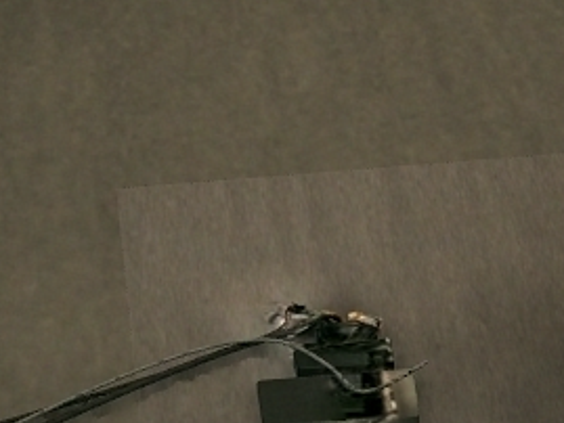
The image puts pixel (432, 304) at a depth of 5.04 m.
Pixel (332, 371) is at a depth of 4.86 m.
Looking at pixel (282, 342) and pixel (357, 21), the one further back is pixel (357, 21).
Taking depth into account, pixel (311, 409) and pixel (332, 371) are 0.11 m apart.
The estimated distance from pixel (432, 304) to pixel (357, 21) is 0.93 m.
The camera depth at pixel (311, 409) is 4.78 m.
